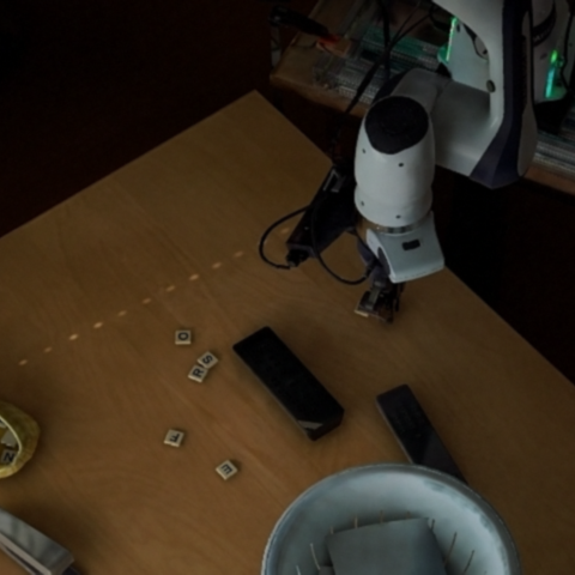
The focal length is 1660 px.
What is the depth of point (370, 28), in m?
2.325
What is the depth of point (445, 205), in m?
3.140
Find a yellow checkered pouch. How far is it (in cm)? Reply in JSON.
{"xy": [16, 417], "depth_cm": 190.4}
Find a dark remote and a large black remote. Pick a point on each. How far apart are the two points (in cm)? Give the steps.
Dark remote: pixel (415, 436), depth ≈ 194.0 cm
Large black remote: pixel (290, 379), depth ≈ 197.8 cm
Gap in the image plane ≈ 16.2 cm
Depth gap = 197.8 - 194.0 = 3.8 cm
Total distance = √(gap in the image plane² + depth gap²) = √(16.2² + 3.8²) = 16.6 cm
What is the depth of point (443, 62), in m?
2.261
